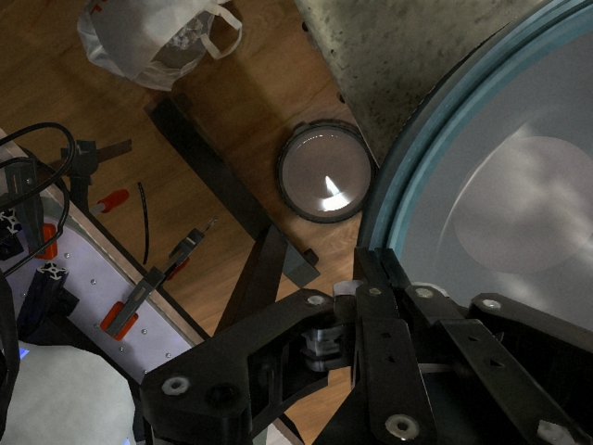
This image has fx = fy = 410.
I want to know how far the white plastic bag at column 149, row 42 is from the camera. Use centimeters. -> 82.2 cm
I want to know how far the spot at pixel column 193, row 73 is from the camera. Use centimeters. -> 115.0 cm
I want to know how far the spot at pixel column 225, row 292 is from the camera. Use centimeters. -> 135.9 cm
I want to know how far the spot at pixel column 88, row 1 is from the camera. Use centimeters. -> 88.1 cm
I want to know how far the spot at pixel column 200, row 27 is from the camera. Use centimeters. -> 92.7 cm
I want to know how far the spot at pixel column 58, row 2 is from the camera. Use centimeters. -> 111.9 cm
